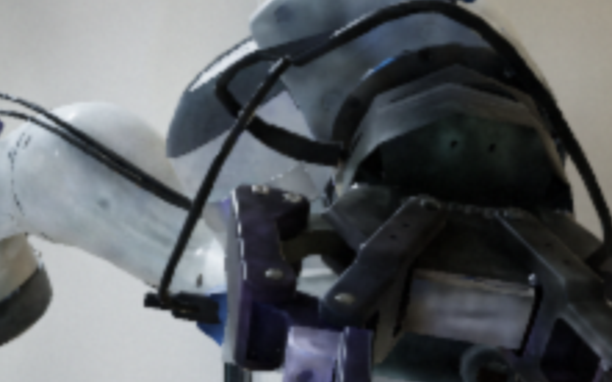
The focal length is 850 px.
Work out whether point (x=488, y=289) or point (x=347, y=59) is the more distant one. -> point (x=347, y=59)
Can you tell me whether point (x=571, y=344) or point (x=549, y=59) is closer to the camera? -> point (x=571, y=344)
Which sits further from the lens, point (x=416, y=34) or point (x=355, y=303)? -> point (x=416, y=34)
